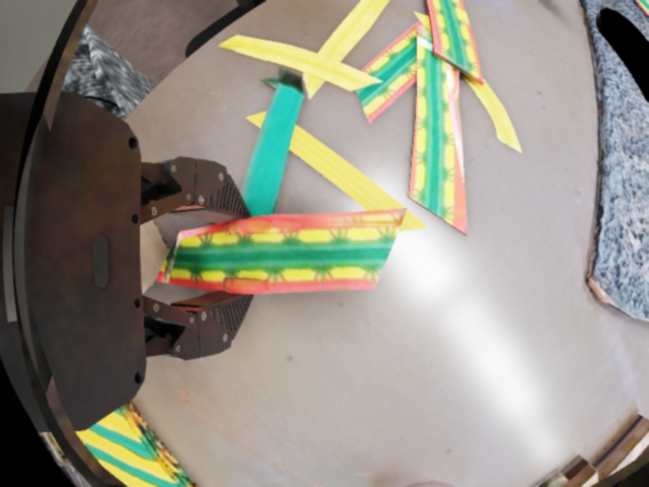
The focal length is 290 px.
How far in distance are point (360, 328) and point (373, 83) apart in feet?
0.702

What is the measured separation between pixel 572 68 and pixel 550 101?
0.084m

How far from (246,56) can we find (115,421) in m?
0.439

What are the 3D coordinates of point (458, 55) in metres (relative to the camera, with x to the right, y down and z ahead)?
(0.128, -0.179, 0.216)

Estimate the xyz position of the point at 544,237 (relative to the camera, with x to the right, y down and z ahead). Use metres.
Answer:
(0.204, -0.005, 0.217)

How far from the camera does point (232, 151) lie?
252mm

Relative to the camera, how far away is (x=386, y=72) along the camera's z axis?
23.6cm

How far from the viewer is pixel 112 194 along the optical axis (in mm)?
62

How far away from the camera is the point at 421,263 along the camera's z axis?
0.230 meters

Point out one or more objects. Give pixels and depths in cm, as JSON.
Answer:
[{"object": "patterned strip", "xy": [356, 250], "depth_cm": 19.5}, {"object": "green strip", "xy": [268, 179], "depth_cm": 24.3}, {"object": "yellow strip", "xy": [380, 199], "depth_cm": 23.2}, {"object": "yellow green striped sheet", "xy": [162, 457], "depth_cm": 23.8}]

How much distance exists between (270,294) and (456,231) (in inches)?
6.59

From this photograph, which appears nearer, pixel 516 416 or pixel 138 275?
pixel 138 275

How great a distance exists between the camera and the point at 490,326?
0.724ft

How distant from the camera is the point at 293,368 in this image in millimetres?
239

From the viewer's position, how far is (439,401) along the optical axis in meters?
0.223

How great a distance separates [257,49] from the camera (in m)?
0.249

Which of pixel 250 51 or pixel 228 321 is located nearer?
pixel 228 321
